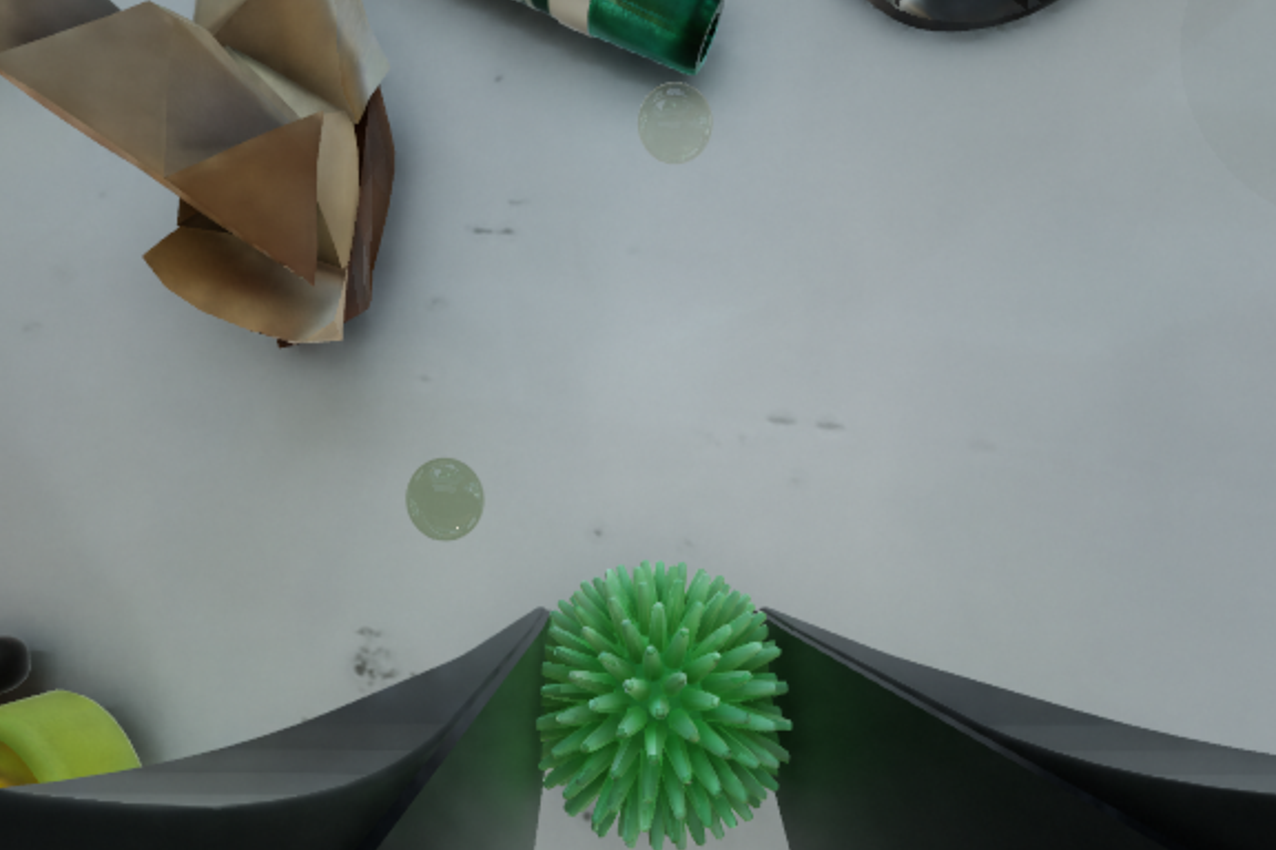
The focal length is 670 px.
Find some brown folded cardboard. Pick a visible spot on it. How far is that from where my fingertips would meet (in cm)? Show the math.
Where the fingertips would meet: at (645, 628), depth ~ 11.2 cm
Brown folded cardboard: at (149, 111), depth ~ 9.9 cm
Forward = object depth - fingertip depth = 9.9 - 11.2 = -1.3 cm
Right of the fingertips ~ -7.4 cm
Down from the fingertips ~ -7.9 cm
Distance = sqrt(forward**2 + right**2 + down**2) = sqrt((-1.3)**2 + (-7.4)**2 + (-7.9)**2) = 10.9 cm
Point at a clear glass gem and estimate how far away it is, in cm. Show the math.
Location: (678, 107)
Edge pixels: (675, 82), (675, 163)
Span in the image = 163 - 82 = 81 px
True span ~ 1.9 cm
Depth = focal length * true span / span in the image = 670 * 1.9 / 81 = 15.7 cm
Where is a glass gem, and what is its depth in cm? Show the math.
Location: (455, 503)
Edge pixels: (445, 458), (445, 542)
Span in the image = 542 - 458 = 84 px
True span ~ 1.9 cm
Depth = focal length * true span / span in the image = 670 * 1.9 / 84 = 15.2 cm
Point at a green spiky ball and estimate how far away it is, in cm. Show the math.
Location: (636, 740)
Edge pixels: (650, 845), (683, 562)
Span in the image = sqrt((683 - 650)**2 + (845 - 562)**2) = 285 px
True span ~ 3.8 cm
Depth = focal length * true span / span in the image = 670 * 3.8 / 285 = 8.9 cm
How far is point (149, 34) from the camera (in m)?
0.100
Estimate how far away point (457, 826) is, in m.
0.047
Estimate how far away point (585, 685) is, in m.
0.086
